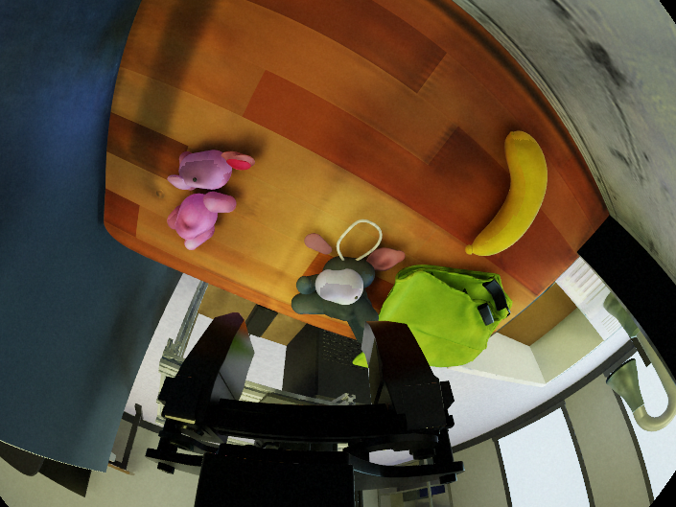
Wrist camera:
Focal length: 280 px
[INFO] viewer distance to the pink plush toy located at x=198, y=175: 133 mm
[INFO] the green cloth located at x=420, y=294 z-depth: 215 mm
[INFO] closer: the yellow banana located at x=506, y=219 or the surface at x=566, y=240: the yellow banana located at x=506, y=219
